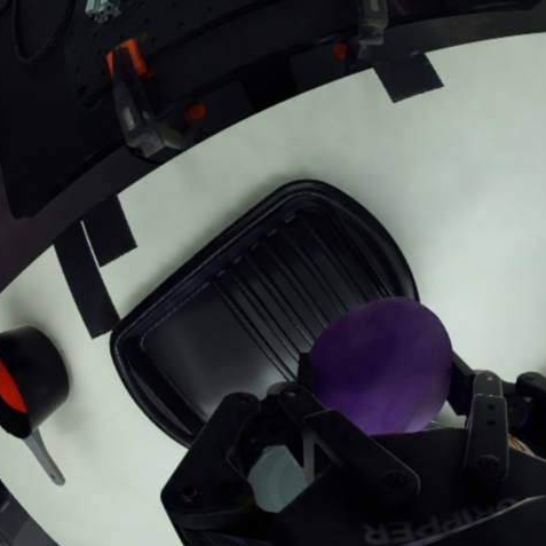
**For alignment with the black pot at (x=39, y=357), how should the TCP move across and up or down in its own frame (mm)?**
310 millimetres left and 50 millimetres down

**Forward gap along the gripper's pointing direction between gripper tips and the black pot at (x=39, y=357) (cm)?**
5.5 centimetres

